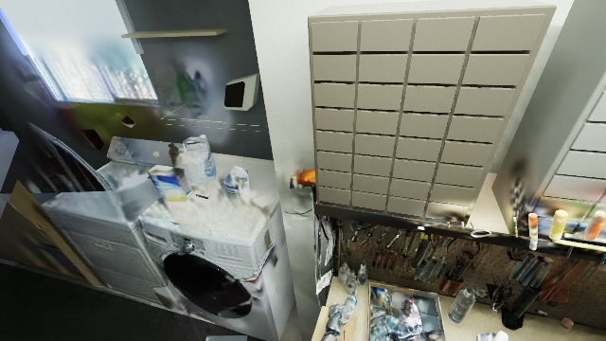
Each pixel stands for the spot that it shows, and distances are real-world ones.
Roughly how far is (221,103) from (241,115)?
16.8 cm

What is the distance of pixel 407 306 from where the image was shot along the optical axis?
933 millimetres

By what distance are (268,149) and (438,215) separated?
1592 mm

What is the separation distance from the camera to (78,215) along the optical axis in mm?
1599

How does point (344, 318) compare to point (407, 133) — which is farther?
point (344, 318)

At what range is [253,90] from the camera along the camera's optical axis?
169.3 cm

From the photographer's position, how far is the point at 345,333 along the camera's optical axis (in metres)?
0.902

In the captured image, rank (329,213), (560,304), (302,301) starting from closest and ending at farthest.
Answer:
1. (329,213)
2. (560,304)
3. (302,301)

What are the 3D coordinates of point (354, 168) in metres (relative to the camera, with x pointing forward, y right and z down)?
(0.545, 0.106, -0.005)

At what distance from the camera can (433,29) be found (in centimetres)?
37.2

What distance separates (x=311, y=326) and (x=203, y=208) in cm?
91.4

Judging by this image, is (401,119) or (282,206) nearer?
(401,119)

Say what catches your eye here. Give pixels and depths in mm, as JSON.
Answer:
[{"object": "grey bottle", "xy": [454, 316], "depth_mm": 896}]

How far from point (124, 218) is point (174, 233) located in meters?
0.454

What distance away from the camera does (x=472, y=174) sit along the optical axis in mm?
477

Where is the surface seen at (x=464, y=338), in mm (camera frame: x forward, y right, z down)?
(879, 534, 556)

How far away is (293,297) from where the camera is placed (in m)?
1.965

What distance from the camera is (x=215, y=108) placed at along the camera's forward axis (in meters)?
1.943
